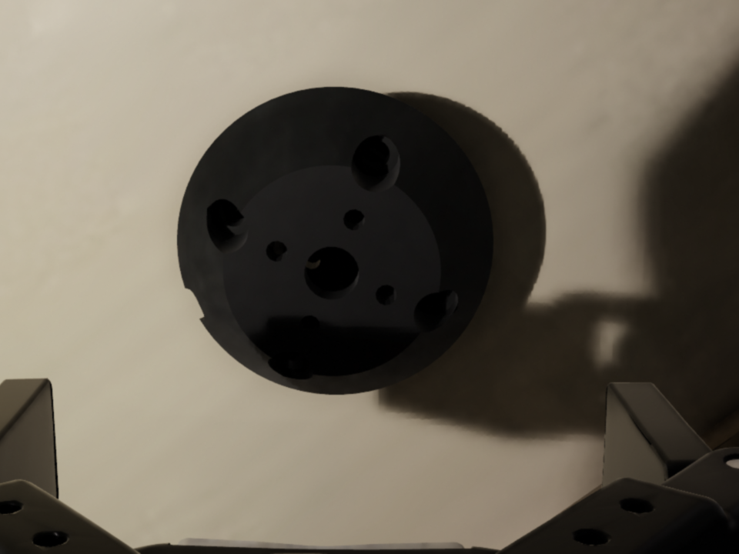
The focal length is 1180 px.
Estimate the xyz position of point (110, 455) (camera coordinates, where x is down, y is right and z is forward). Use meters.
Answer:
(0.051, -0.074, 0.333)

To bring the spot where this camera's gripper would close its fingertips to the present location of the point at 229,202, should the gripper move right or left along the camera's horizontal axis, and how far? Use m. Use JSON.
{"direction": "left", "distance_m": 0.026}

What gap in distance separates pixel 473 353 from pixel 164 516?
10.1 centimetres

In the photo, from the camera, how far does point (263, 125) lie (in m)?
0.26

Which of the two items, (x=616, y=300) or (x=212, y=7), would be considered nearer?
(x=212, y=7)

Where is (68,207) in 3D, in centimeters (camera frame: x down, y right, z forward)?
(-1.9, -8.1, 31.5)

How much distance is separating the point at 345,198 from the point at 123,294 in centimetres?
9.7

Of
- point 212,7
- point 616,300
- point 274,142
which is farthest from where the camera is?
point 616,300

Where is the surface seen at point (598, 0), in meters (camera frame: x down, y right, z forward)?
(-0.070, 0.058, 0.301)

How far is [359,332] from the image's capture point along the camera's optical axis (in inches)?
10.12

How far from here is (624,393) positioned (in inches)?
6.88

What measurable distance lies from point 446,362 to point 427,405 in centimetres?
1.3

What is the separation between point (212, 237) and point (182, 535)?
0.384ft

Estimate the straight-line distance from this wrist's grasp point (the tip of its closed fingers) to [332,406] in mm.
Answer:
133

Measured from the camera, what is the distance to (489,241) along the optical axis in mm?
275

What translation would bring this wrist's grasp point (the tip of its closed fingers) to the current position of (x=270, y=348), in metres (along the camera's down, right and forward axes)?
(-0.008, -0.015, 0.061)

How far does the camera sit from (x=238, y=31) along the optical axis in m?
0.30

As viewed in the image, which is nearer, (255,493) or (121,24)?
(121,24)

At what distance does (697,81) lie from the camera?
307 millimetres

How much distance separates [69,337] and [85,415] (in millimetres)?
23

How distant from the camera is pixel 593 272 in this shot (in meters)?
0.32

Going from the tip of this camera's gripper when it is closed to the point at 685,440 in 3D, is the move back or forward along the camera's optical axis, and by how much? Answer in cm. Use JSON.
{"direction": "back", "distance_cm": 4.2}

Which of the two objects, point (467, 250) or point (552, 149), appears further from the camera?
point (552, 149)

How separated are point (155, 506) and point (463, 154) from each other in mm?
142

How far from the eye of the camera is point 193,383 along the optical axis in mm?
328

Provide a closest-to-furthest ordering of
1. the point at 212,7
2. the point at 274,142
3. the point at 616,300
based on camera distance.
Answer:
the point at 274,142, the point at 212,7, the point at 616,300

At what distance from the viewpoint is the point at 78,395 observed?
32.9cm
